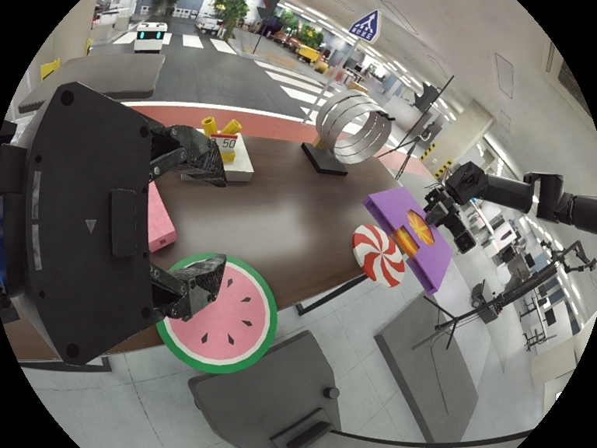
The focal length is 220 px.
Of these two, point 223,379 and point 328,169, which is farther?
point 223,379

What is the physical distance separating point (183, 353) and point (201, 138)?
0.598ft

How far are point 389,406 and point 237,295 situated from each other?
62.05 inches

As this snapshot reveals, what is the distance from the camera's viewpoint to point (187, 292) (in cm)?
11.1

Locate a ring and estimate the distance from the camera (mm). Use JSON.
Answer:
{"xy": [346, 103], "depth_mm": 346}

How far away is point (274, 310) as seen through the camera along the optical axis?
0.23m

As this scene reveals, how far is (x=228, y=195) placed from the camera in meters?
0.30

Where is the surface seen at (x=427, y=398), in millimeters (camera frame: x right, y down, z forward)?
(987, 1331, 1044)

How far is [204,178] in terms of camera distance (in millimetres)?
158

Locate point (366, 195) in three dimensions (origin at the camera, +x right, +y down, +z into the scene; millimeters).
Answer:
(162, -68, 494)

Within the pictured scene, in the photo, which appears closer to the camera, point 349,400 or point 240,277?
point 240,277

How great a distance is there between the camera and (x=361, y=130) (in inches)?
18.45

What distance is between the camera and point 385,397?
1047 millimetres

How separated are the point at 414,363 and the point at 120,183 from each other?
5.963 ft

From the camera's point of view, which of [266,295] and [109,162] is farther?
[266,295]

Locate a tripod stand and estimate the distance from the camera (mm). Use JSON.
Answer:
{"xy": [448, 324], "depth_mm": 1267}

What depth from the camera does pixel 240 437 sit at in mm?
462

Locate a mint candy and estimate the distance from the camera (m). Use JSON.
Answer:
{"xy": [388, 262], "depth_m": 0.370}

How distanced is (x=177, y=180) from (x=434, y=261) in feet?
1.24

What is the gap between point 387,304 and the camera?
61.76 inches
